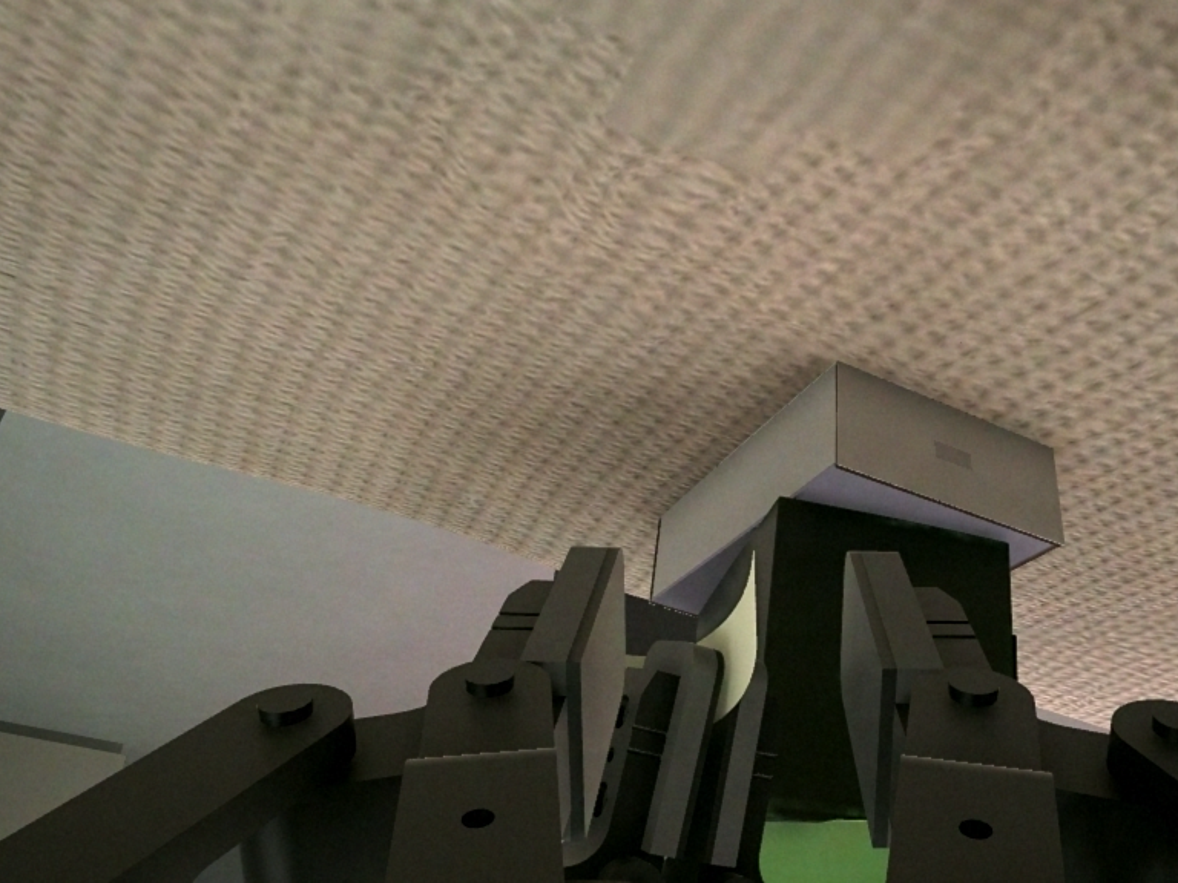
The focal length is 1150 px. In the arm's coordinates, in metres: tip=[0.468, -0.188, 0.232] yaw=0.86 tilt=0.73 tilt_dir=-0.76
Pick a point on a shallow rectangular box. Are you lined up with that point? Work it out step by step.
Shallow rectangular box: pixel (974, 485)
Where the gripper would land, going straight down: above the image
Gap right in the image: about 0.072 m
Gap up in the image: about -0.188 m
Image right, in the arm's axes = (cos(yaw), sin(yaw)) = (cos(0.86), sin(0.86)) = (0.652, 0.758)
Image up, in the arm's axes = (-sin(yaw), cos(yaw)) = (-0.758, 0.652)
Move = gap right * image right + gap up * image up = 0.072 * (0.652, 0.758) + (-0.188) * (-0.758, 0.652) = (0.189, -0.068) m
Target = tip + move = (0.468, -0.188) + (0.189, -0.068) = (0.657, -0.256) m
Distance to move = sqrt(0.189^2 + (-0.068)^2) = 0.201 m
Lined up (within 0.02 m)? 0.201 >= 0.02, so no
